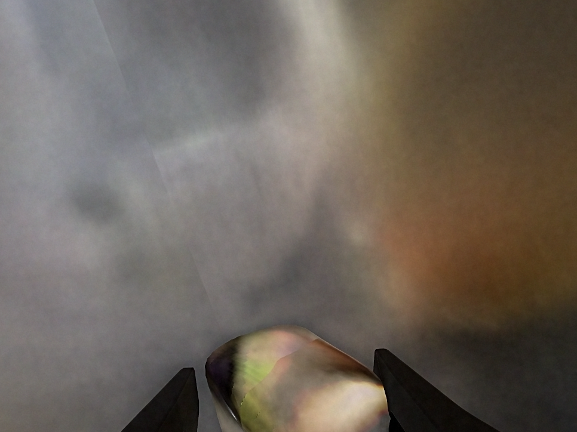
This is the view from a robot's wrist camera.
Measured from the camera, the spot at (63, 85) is 8.8 cm away.
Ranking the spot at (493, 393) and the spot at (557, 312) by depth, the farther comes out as the spot at (493, 393).
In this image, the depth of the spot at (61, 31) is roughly 8.6 cm.
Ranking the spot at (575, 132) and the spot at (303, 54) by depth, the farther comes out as the spot at (303, 54).
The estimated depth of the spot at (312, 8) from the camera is 8.2 cm.
